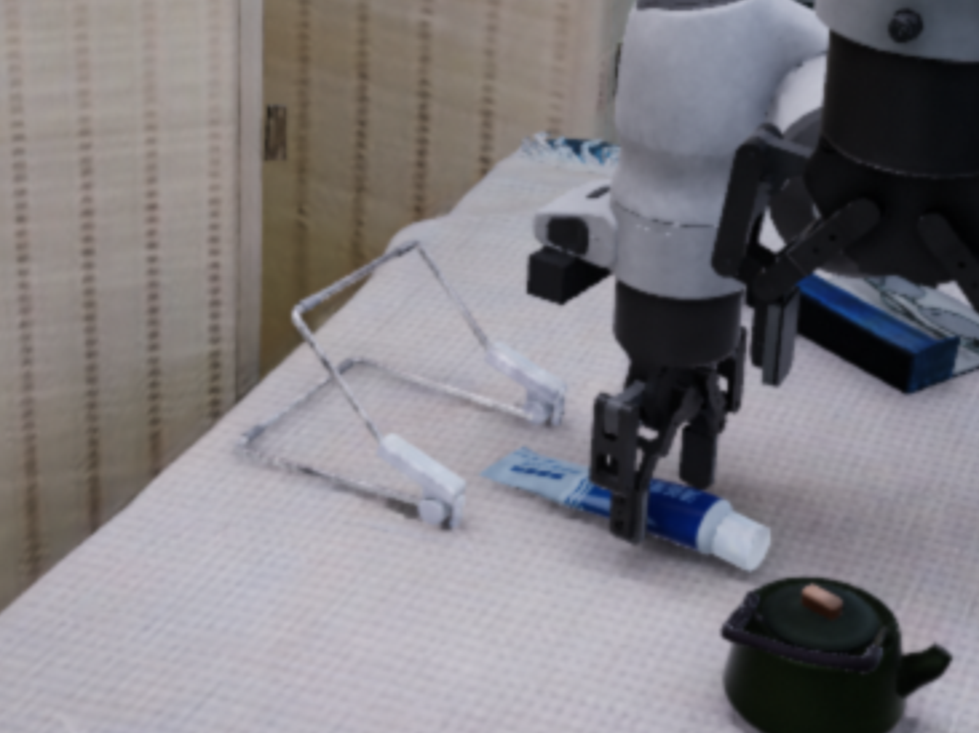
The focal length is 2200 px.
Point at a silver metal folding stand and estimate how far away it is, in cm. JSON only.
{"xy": [450, 488], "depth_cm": 133.7}
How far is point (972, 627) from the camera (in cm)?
127.1
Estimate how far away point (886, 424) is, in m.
1.489
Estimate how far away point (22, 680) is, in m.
1.199
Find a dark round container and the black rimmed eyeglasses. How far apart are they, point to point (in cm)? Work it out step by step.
Dark round container: at (793, 712), depth ~ 114.9 cm
Black rimmed eyeglasses: at (966, 330), depth ~ 159.1 cm
Difference in the image plane ~ 25.4 cm
Depth difference = 159.1 - 114.9 = 44.2 cm
Straight-line distance = sqrt(difference in the image plane**2 + depth difference**2) = sqrt(25.4**2 + 44.2**2) = 51.0 cm
